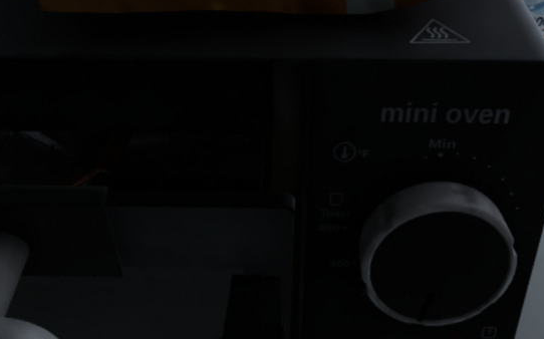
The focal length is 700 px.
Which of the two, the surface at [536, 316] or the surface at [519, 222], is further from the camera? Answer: surface at [536, 316]
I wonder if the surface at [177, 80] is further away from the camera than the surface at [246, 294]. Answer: yep
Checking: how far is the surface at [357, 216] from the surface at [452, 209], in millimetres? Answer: 32
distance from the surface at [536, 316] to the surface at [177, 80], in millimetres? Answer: 274
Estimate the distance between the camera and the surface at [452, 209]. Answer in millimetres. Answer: 177
